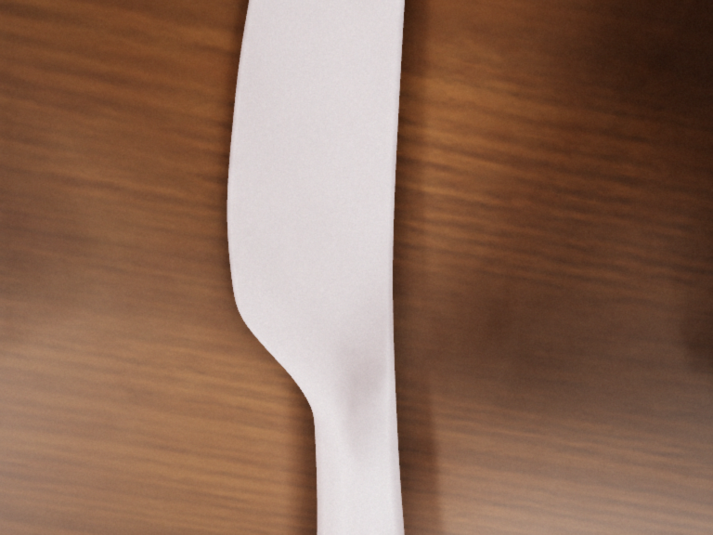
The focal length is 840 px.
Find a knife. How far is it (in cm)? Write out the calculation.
Location: (295, 274)
Edges: (230, 267), (392, 267)
Span in the image = 392 − 230 = 162 px
Physical span ≈ 2.1 cm
Distance = focal length × physical span ÷ span in the image = 840 × 2.1 ÷ 162 = 10.9 cm
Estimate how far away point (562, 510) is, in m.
0.130
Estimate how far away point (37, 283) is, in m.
0.114
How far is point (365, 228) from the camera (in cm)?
10.6
